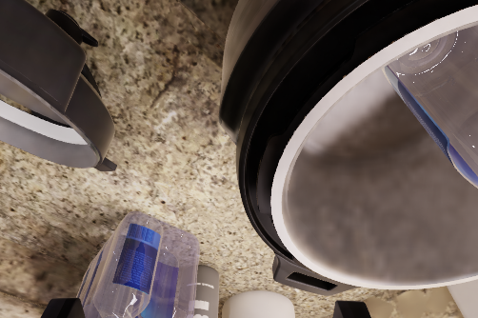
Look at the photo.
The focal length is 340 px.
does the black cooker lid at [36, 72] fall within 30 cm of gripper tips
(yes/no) yes
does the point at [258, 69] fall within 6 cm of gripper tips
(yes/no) no
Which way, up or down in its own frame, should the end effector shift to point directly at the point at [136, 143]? down
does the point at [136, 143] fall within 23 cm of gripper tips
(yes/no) no
